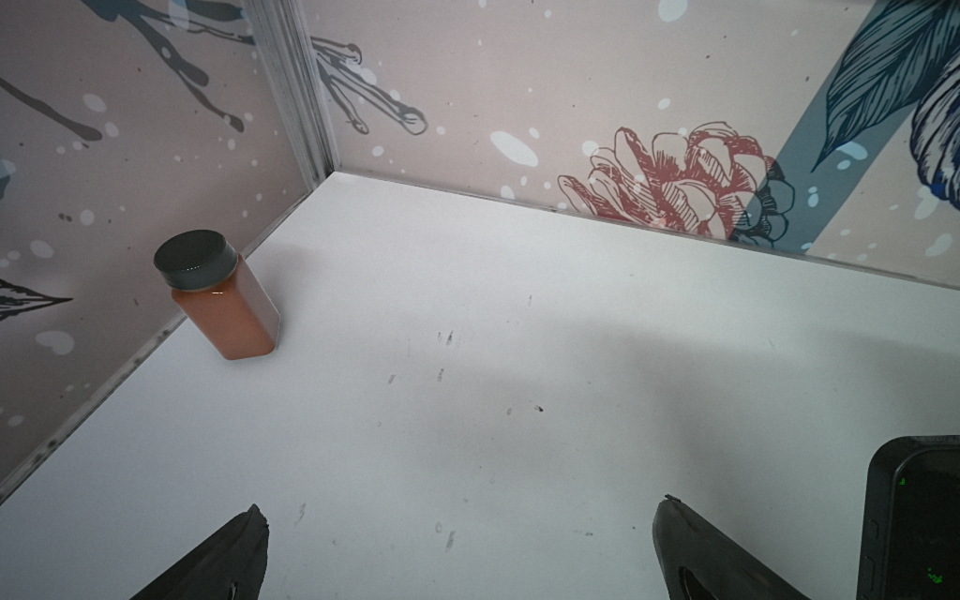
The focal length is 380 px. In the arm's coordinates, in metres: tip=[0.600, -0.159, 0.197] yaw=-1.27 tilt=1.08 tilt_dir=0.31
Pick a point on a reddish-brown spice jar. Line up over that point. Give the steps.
Reddish-brown spice jar: pixel (238, 320)
Spot straight below the gripper: (464, 580)
Gap right in the image ~ -0.167 m
Gap up in the image ~ 0.154 m
Image right, in the arm's axes = (cos(yaw), sin(yaw)) = (cos(-1.27), sin(-1.27)) = (0.296, -0.955)
Image up, in the arm's axes = (-sin(yaw), cos(yaw)) = (0.955, 0.296)
Move = gap right * image right + gap up * image up = -0.167 * (0.296, -0.955) + 0.154 * (0.955, 0.296) = (0.098, 0.205) m
New position = tip + move = (0.600, -0.159) + (0.098, 0.205) = (0.698, 0.046) m
Length of the move = sqrt(0.098**2 + 0.205**2) = 0.227 m
Lined up already (within 0.02 m)? 0.227 >= 0.02, so no
